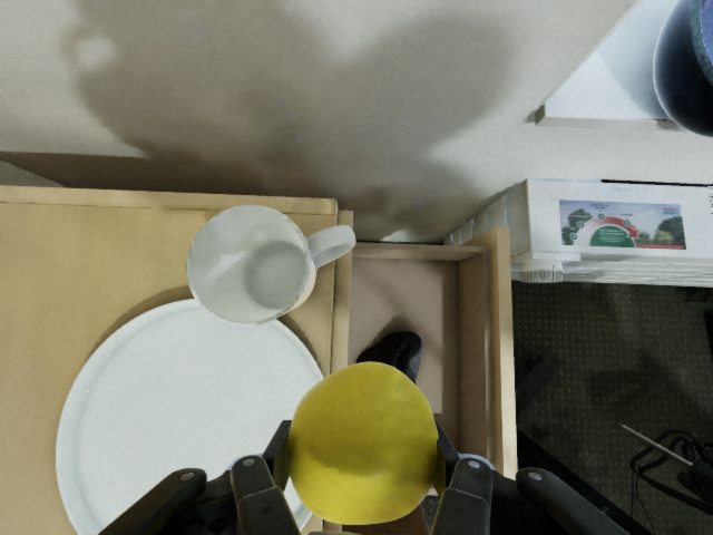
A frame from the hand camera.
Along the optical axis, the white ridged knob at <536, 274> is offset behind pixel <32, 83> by 166 millimetres.
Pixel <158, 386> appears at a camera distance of 283 millimetres.
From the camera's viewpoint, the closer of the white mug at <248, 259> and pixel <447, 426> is the white mug at <248, 259>.
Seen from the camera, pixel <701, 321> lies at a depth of 1024 millimetres.
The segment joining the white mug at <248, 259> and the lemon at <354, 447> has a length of 233 millimetres.
